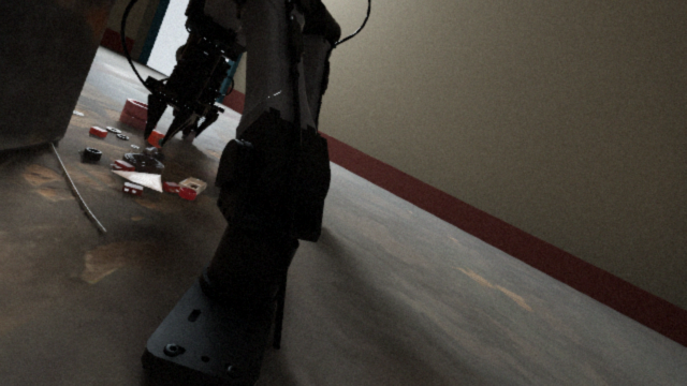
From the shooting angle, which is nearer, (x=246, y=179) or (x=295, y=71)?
(x=246, y=179)

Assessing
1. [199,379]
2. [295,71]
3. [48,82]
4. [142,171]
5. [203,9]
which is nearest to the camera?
[199,379]

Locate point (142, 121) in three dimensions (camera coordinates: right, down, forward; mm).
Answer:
(-443, -157, 721)

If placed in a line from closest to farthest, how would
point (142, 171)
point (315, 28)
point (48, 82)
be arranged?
point (48, 82)
point (142, 171)
point (315, 28)

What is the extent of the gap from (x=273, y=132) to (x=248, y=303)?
137mm

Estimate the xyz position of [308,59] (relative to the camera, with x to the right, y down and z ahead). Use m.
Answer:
(-0.074, -0.283, 0.695)

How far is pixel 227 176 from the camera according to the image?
0.249 meters

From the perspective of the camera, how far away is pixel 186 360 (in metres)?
0.193

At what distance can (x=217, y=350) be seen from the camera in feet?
0.692

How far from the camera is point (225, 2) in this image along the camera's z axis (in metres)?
0.509

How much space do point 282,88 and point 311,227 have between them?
0.131 metres

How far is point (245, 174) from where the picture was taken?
24.8 centimetres

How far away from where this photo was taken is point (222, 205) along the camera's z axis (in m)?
0.257

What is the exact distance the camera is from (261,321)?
25.9cm

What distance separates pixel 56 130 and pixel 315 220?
0.398 meters

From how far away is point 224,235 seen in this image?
263 mm

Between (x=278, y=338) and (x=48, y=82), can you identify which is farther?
(x=48, y=82)

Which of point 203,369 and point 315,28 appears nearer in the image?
point 203,369

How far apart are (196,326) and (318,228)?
0.386 ft

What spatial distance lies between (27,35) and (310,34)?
471 millimetres

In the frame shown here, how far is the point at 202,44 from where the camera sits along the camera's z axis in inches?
22.31

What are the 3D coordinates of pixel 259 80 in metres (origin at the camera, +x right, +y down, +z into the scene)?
(-0.080, -0.106, 0.311)

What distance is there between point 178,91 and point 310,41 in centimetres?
28.4
